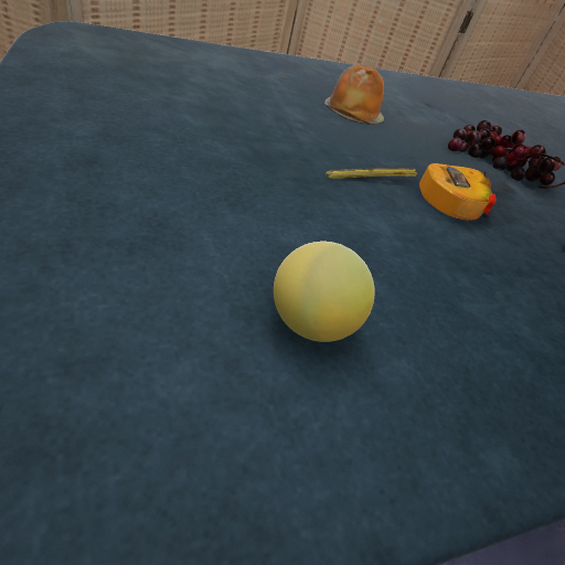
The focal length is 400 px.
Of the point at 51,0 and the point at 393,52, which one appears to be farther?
the point at 393,52

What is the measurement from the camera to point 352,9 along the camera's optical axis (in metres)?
1.042

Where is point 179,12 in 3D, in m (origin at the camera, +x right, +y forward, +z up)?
(-0.243, 0.934, 0.636)

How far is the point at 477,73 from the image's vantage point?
1.317 meters

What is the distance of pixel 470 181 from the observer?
0.411 m

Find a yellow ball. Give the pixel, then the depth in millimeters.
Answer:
(334,308), 212 millimeters

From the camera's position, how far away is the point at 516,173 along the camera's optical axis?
495mm

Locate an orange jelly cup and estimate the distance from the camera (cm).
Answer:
(345, 100), 51.9 cm

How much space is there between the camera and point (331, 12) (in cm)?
103.7

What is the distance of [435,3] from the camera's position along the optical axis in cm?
107.9

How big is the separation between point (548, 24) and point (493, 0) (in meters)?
0.414

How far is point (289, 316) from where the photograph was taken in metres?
0.223

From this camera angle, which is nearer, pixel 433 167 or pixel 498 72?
pixel 433 167

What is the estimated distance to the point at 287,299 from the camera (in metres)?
0.220

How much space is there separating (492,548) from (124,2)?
1.223 meters

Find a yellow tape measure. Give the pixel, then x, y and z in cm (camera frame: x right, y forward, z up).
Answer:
[454,182], at (17.3, 39.9, 10.1)

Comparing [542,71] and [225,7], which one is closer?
[225,7]

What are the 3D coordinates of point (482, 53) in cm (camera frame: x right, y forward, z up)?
(63.7, 125.9, 72.8)

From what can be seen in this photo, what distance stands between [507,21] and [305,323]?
4.818 ft

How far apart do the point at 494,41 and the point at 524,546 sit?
137.6 centimetres
